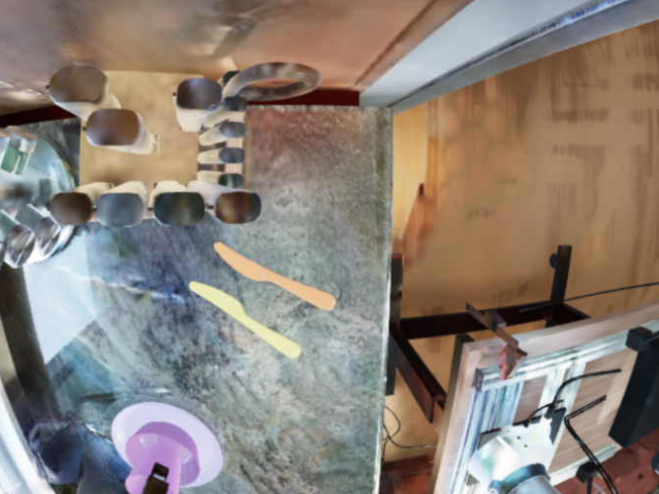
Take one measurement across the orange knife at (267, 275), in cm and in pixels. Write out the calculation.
True size ≈ 16.6 cm
Edges: (216, 251), (333, 307)
Apparent size = √((333 - 216)² + (307 - 251)²) = 130 px
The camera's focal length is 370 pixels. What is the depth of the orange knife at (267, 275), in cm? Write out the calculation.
Distance from the camera = focal length × true size / apparent size = 370 × 16.6 / 130 = 47.2 cm
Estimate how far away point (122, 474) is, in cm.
43.0
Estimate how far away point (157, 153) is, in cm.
23.1
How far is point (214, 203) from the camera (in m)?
0.15
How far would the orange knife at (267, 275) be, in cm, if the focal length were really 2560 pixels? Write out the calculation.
Distance from the camera = focal length × true size / apparent size = 2560 × 16.6 / 130 = 326.9 cm
